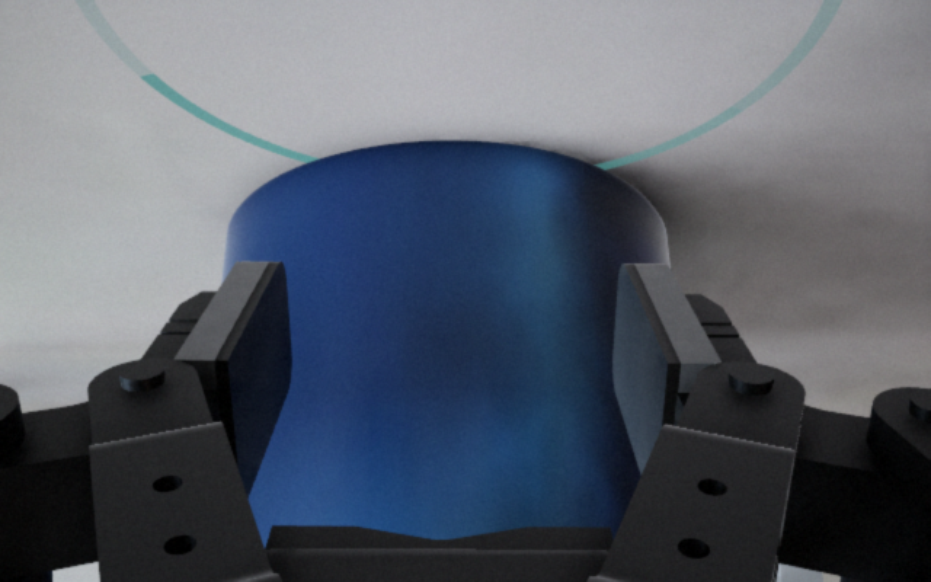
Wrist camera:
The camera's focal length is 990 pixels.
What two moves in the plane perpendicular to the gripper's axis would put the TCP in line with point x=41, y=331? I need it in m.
0.124 meters left; 0.059 meters down
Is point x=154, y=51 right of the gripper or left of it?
Left
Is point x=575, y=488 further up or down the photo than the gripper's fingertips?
Down
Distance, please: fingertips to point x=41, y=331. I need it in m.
About 0.187 meters
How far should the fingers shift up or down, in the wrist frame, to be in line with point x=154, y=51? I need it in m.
0.038 meters up
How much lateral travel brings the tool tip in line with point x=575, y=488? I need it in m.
0.021 meters right
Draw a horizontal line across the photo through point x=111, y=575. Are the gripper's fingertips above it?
Yes
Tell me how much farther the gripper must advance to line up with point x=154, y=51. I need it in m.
About 0.030 meters
